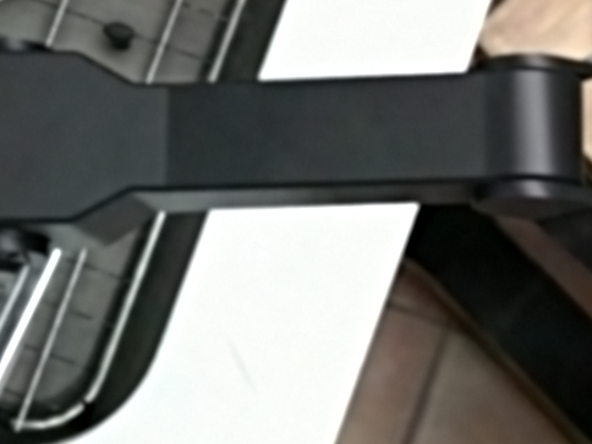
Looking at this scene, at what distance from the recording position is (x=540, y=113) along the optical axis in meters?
0.772

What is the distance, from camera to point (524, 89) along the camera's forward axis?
2.537 feet

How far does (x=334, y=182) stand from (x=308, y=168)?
10 mm

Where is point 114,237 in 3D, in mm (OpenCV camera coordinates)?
(-65, 6, 831)

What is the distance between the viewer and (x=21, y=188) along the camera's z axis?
2.617 ft

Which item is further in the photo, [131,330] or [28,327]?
[131,330]

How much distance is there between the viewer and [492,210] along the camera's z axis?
2.603 ft

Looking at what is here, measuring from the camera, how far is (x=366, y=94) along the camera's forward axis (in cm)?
78.7

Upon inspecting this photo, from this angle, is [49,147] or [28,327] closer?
[49,147]

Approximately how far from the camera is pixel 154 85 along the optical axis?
804mm

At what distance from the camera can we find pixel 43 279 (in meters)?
0.966

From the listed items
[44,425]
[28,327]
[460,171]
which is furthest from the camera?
[44,425]

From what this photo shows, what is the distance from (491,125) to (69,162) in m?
0.144

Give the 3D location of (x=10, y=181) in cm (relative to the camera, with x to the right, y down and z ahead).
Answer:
(-9.8, -1.4, 79.8)

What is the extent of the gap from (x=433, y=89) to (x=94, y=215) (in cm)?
12.3

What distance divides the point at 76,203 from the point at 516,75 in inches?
6.10

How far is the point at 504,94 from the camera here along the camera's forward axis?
0.775m

